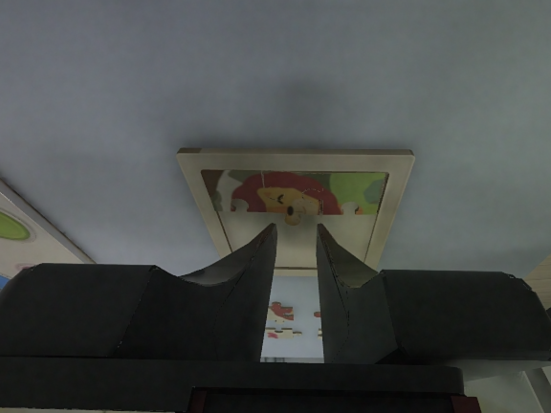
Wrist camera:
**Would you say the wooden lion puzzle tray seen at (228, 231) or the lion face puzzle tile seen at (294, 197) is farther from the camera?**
wooden lion puzzle tray

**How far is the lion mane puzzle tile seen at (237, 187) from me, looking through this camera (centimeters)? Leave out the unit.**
13.8

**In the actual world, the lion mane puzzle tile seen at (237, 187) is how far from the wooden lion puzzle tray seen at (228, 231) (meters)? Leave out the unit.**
0.042

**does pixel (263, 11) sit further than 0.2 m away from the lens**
no

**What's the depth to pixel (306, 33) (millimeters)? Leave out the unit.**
89

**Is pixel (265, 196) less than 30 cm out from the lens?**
yes

